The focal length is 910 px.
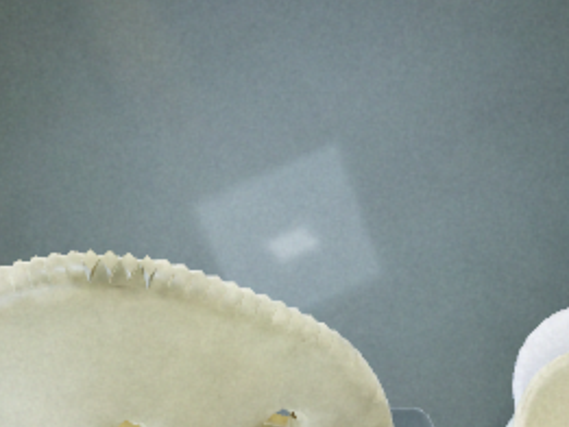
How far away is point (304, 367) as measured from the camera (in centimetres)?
7.9

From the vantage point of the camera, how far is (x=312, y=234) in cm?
41.9

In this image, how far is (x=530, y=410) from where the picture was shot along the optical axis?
265 millimetres

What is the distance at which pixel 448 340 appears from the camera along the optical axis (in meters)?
0.41

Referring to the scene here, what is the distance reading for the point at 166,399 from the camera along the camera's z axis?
0.260ft

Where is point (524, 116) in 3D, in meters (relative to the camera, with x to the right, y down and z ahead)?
(0.109, -0.044, 0.441)

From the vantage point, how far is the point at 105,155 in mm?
428

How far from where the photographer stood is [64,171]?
0.42 meters

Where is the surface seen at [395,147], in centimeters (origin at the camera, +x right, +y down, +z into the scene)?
(5.0, -3.1, 43.4)

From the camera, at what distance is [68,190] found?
422 millimetres

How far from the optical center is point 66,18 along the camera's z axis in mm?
451
